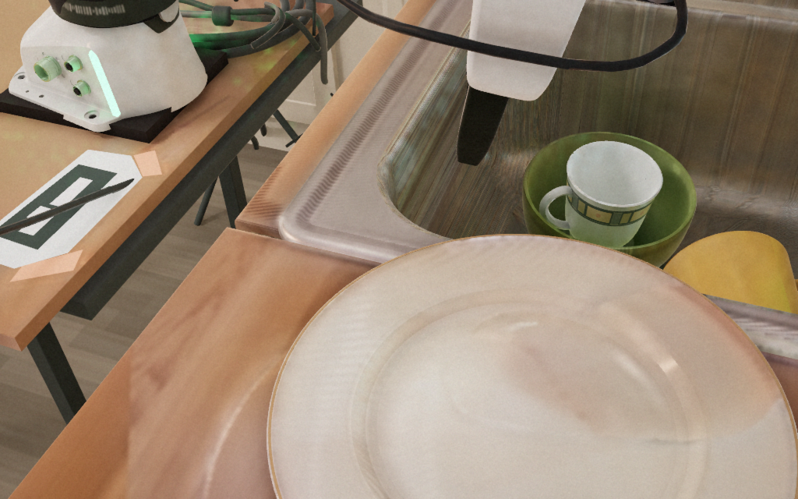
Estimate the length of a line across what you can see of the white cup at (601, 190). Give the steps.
Actual size ≈ 8.1 cm
Edge pixels: (566, 171), (645, 214)
Size in the image = √((645 − 566)² + (214 − 171)²) = 90 px
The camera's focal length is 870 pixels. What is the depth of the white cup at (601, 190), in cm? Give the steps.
Depth = focal length × actual size / size in the image = 870 × 8.1 / 90 = 78.3 cm
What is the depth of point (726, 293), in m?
0.67
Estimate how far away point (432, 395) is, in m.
0.47
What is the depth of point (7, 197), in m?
0.87
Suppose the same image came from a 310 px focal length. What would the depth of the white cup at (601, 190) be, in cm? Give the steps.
Depth = focal length × actual size / size in the image = 310 × 8.1 / 90 = 27.9 cm
